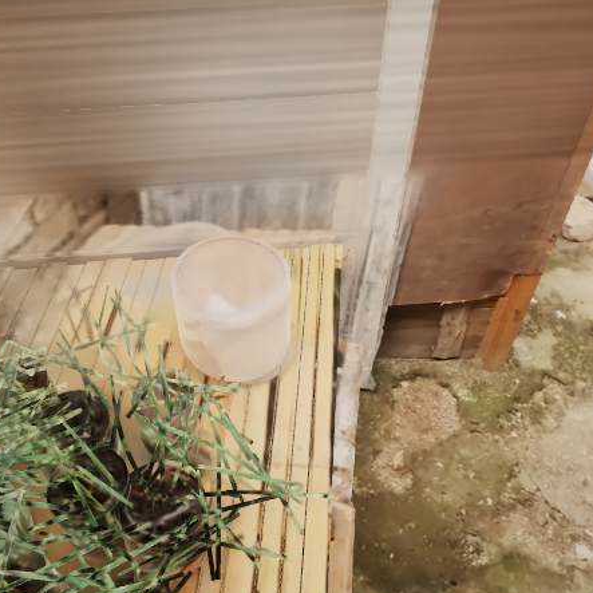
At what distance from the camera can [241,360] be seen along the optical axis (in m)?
0.765

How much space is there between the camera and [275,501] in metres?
0.697

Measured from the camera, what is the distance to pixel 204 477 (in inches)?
28.08

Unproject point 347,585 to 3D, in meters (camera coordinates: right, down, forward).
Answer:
(0.054, 0.312, 0.698)

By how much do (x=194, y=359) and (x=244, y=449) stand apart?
20.3 centimetres

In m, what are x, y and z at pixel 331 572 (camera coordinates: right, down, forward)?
(0.037, 0.299, 0.700)

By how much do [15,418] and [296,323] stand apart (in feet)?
1.305

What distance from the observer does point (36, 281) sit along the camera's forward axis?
0.908 metres

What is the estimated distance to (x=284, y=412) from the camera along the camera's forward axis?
772 mm

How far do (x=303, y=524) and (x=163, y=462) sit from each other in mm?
183

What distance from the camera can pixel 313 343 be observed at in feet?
2.771

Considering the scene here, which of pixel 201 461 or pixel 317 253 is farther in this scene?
pixel 317 253

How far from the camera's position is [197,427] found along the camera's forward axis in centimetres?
72.8

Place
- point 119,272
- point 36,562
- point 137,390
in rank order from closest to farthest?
point 36,562
point 137,390
point 119,272

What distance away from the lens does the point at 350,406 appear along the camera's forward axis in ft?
2.967

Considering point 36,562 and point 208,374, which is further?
point 208,374

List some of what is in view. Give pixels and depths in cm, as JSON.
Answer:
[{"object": "translucent jar", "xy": [220, 304], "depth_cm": 73.2}]

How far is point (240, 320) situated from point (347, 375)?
1.076ft
